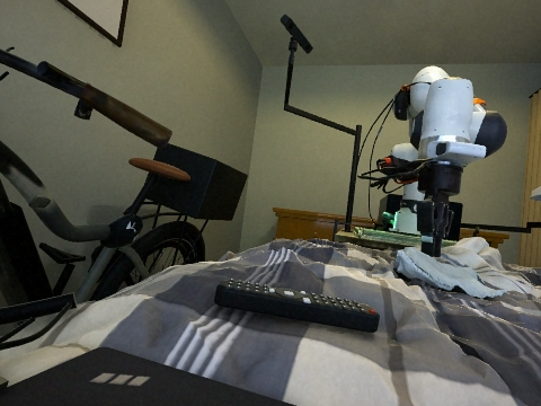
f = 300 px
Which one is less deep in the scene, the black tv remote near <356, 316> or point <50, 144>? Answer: the black tv remote near <356, 316>
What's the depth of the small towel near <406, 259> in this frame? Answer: 52.1 centimetres
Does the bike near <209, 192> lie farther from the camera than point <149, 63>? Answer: no
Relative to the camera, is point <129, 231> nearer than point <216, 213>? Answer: yes
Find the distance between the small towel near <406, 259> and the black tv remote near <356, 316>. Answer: 27.5 centimetres
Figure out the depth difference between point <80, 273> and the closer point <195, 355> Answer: 116.2 centimetres
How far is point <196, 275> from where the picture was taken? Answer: 35.5 centimetres
